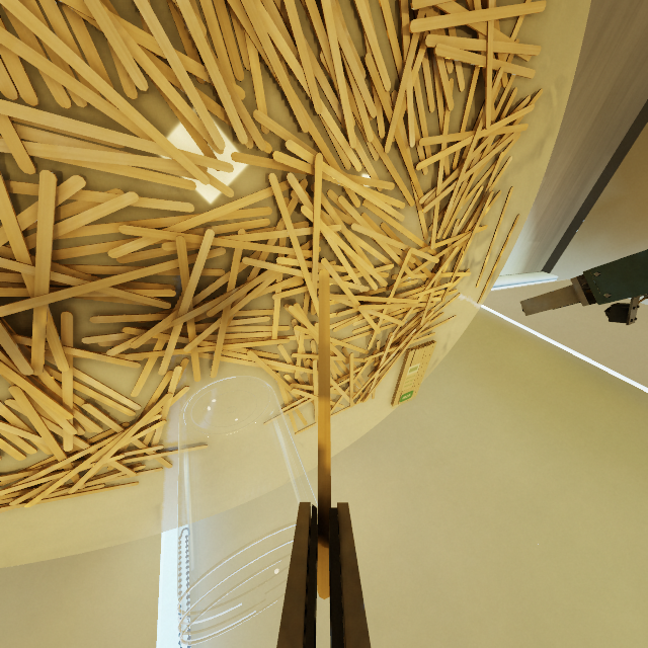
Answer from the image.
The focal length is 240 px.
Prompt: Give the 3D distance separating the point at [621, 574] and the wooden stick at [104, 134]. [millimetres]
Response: About 826 mm

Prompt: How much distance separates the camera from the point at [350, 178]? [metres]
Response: About 0.196 m

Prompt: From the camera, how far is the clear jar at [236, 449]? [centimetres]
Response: About 18.6 cm

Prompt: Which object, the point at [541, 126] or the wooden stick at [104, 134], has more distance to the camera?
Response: The point at [541, 126]

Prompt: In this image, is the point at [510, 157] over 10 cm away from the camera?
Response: Yes

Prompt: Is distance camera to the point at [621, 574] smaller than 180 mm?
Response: No

